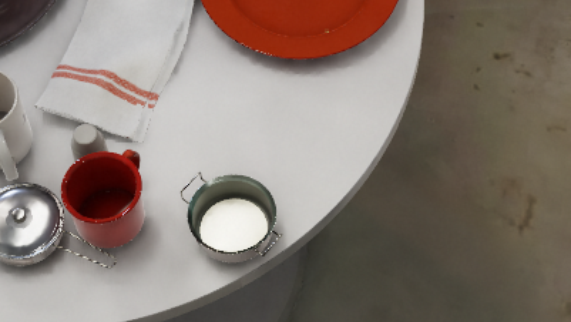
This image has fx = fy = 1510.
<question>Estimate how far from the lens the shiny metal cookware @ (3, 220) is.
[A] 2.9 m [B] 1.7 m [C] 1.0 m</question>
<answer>[B]</answer>
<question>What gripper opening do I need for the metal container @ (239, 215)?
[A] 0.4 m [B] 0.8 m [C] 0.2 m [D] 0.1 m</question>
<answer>[D]</answer>
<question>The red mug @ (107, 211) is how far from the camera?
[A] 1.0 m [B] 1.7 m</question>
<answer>[B]</answer>
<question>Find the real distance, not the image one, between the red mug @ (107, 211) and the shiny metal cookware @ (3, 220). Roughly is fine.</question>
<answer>0.1 m</answer>
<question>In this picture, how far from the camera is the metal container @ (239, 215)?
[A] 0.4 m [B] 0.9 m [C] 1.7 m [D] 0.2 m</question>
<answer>[C]</answer>
